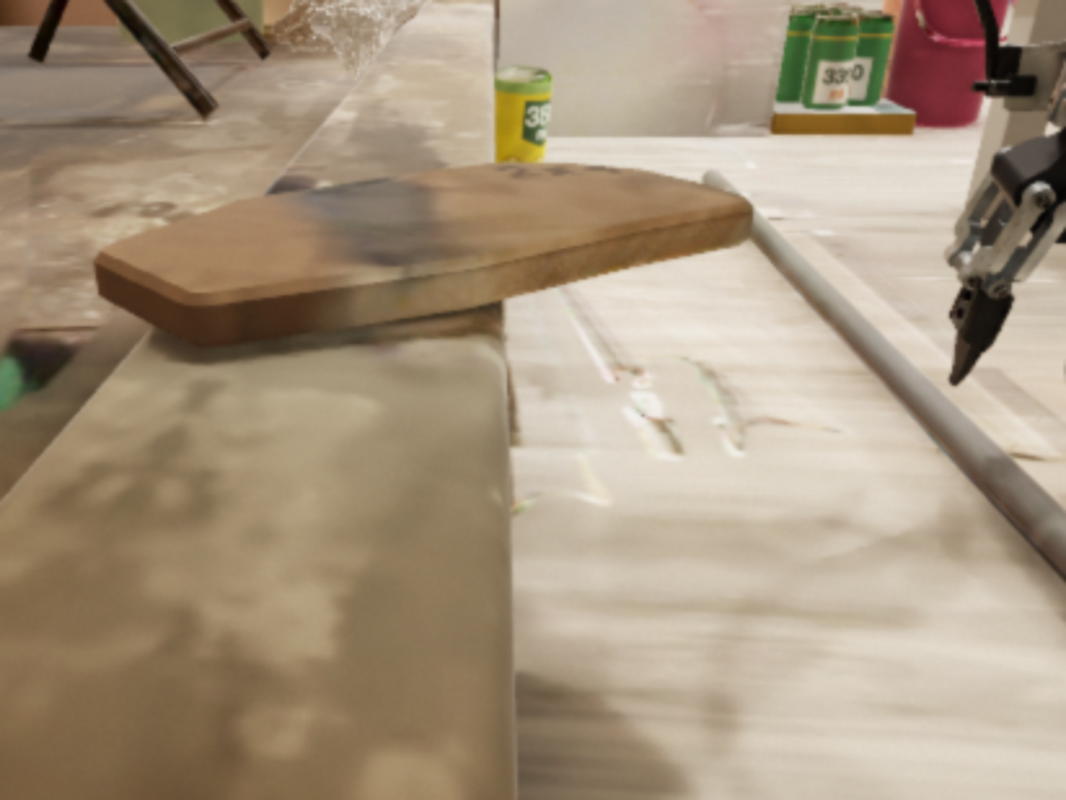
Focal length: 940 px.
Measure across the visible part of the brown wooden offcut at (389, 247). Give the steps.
True size ≈ 19.6 cm
Edges: (98, 293), (739, 194)
Size in pixels = √((739 - 98)² + (293 - 194)²) = 649 px
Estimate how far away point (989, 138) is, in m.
0.88
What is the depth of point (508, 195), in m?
0.30
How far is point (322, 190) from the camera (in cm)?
30.7
